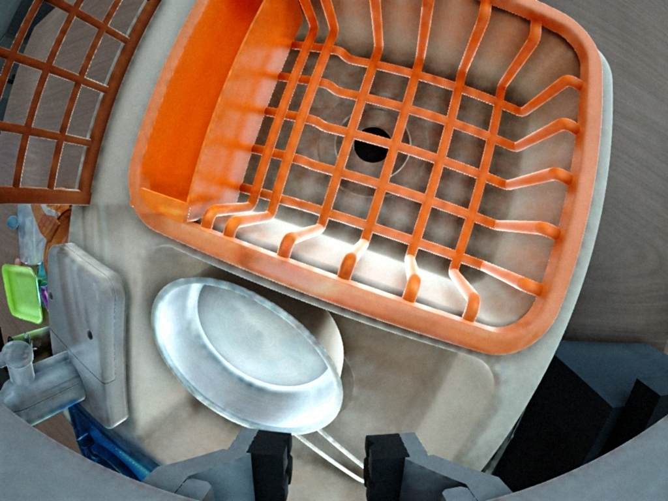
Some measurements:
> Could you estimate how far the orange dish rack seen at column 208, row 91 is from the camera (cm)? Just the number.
11.1
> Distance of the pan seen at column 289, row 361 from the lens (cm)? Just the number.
14.9
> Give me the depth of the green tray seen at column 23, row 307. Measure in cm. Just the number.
27.9
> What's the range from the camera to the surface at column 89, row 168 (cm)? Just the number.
10.5
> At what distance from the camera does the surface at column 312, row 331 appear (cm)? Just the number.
10.7
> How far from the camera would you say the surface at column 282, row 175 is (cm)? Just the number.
11.9
